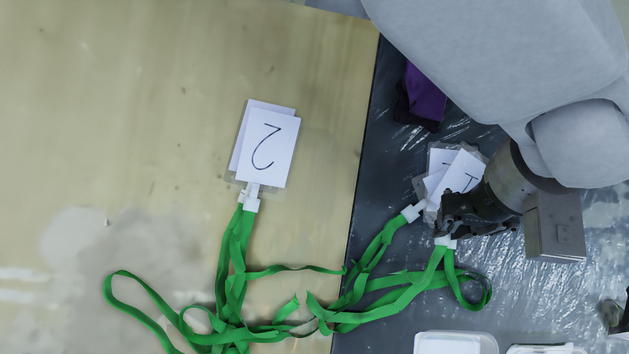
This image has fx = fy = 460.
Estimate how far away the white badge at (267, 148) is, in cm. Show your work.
Real size ≈ 14.3 cm
Opposite edges: (253, 211), (276, 112)
Apparent size = √((276 - 253)² + (211 - 112)²) = 102 px
Depth = focal length · real size / apparent size = 460 · 14.3 / 102 = 64.5 cm
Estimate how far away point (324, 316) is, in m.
0.616
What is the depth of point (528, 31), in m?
0.244
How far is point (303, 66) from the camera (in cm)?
65.7
